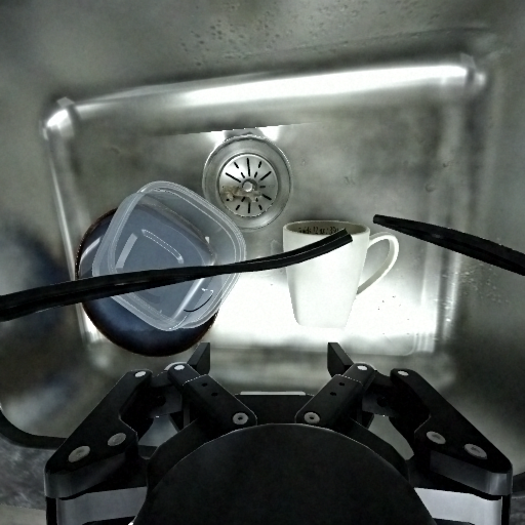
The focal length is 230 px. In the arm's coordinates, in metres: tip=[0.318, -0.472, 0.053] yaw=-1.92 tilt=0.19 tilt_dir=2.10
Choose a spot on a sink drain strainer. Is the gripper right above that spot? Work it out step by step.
Sink drain strainer: pixel (250, 171)
Spot straight below the gripper: (279, 289)
Gap right in the picture ≈ -0.043 m
Gap up in the picture ≈ 0.163 m
Picture right, in the arm's axes = (cos(yaw), sin(yaw)) = (cos(-1.92), sin(-1.92)) = (-0.342, -0.940)
Picture up, in the arm's axes = (-sin(yaw), cos(yaw)) = (0.940, -0.342)
Move = gap right · picture right + gap up · picture up = -0.043 · (-0.342, -0.940) + 0.163 · (0.940, -0.342) = (0.168, -0.015) m
Target = tip + move = (0.318, -0.472) + (0.168, -0.015) = (0.486, -0.487) m
Length of the move = √(0.168² + (-0.015)²) = 0.169 m
Lined up (within 0.02 m)? 0.169 ≥ 0.02, so no
